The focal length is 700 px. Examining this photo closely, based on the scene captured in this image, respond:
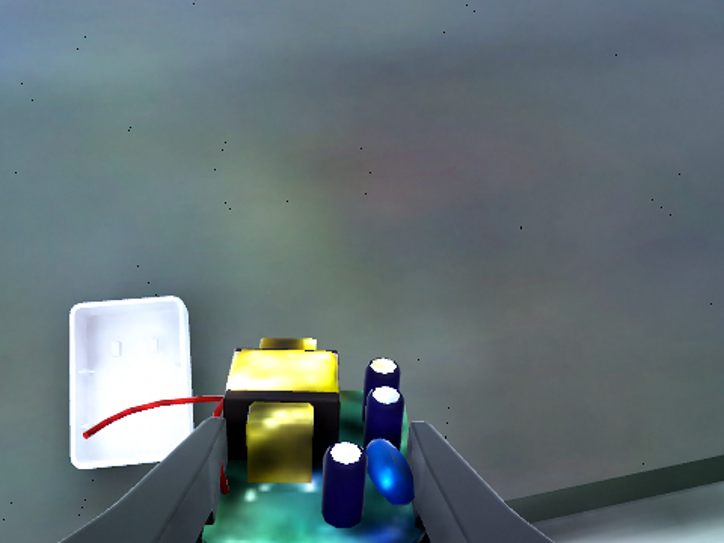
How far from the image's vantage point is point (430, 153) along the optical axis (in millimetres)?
329

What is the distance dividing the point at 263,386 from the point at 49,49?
314 millimetres

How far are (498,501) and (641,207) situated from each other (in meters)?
0.26

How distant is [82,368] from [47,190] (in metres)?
0.11

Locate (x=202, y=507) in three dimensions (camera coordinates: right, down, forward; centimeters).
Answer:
(-2.1, 3.1, 9.2)

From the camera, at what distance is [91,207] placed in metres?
0.30

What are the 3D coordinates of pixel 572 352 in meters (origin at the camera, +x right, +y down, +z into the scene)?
(0.081, 0.031, 0.272)

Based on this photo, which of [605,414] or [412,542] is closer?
[412,542]

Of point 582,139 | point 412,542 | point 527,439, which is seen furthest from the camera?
point 582,139

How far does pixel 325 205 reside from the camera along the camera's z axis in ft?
1.01

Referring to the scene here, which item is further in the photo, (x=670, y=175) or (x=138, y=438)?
(x=670, y=175)

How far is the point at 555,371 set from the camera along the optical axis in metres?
0.27

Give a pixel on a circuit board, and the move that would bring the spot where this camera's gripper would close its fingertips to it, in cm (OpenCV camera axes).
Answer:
(347, 478), offset (0.5, 0.0, -1.7)

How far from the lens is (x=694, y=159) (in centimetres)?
33.6

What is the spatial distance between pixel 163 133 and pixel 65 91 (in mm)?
58

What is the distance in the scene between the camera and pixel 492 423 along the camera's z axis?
253 millimetres

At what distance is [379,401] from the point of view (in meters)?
0.11

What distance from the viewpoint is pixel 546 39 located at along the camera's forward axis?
382mm
